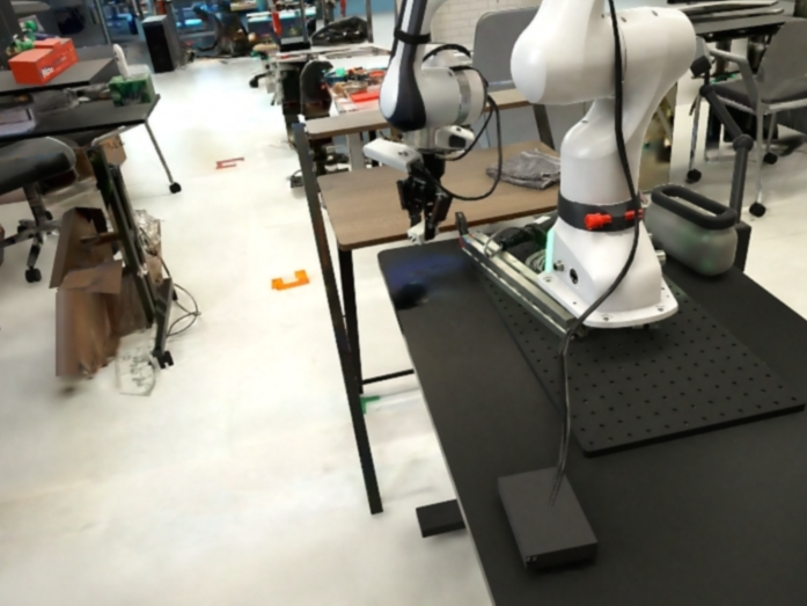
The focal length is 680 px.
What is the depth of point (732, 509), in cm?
74.4
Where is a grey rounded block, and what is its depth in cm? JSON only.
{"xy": [686, 225], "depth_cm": 116.4}
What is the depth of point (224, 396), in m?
2.158
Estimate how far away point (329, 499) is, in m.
1.740
